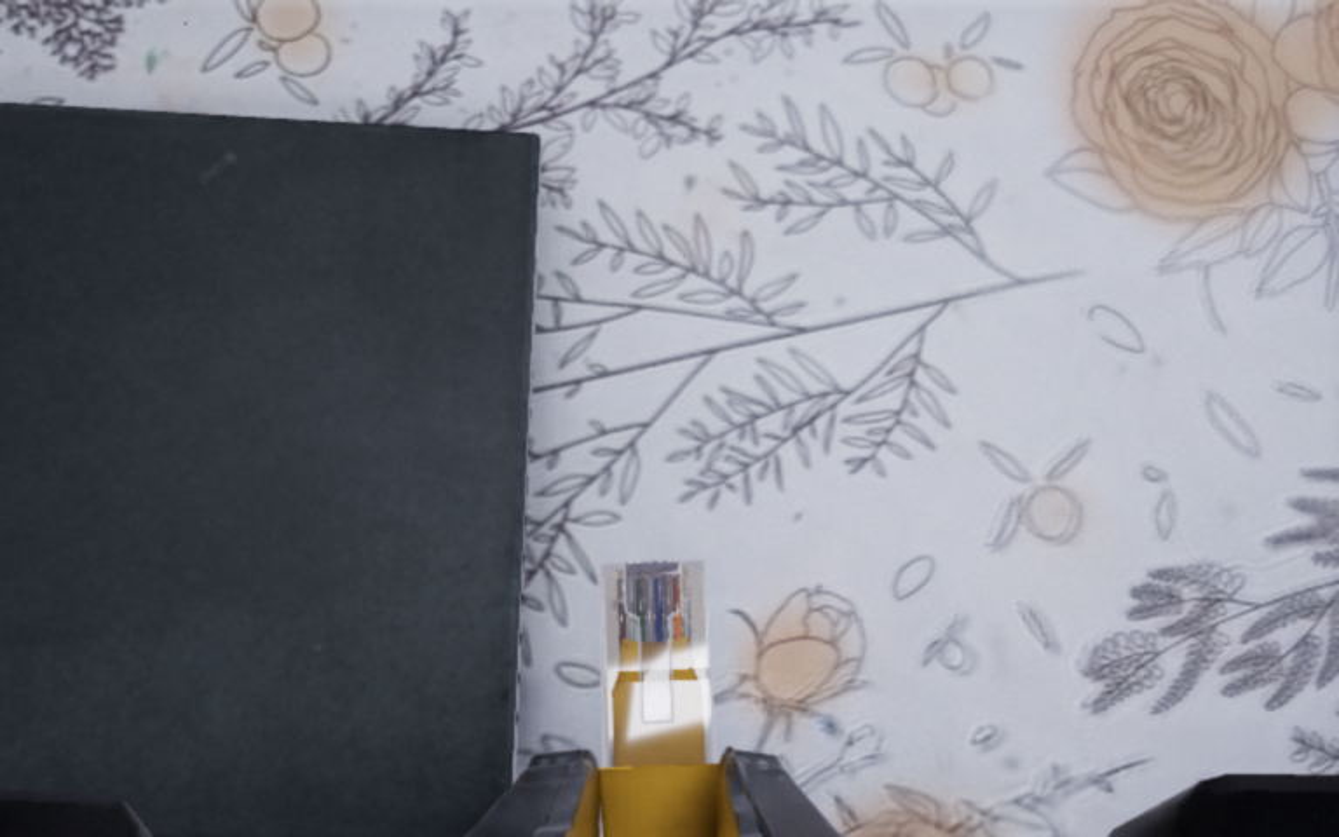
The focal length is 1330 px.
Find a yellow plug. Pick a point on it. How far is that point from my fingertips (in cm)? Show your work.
Where the fingertips would meet: at (659, 708), depth: about 13.7 cm
Yellow plug: at (649, 605), depth: about 14.2 cm
Ahead = object depth - fingertip depth = 14.2 - 13.7 = 0.5 cm
Right of the fingertips: about -0.1 cm
Down from the fingertips: about -1.0 cm
Total distance = sqrt(ahead^2 + right^2 + down^2) = sqrt(0.5^2 + (-0.1)^2 + (-1.0)^2) = 1.1 cm
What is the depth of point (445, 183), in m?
0.190
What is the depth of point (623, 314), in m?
0.215
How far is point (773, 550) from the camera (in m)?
0.210
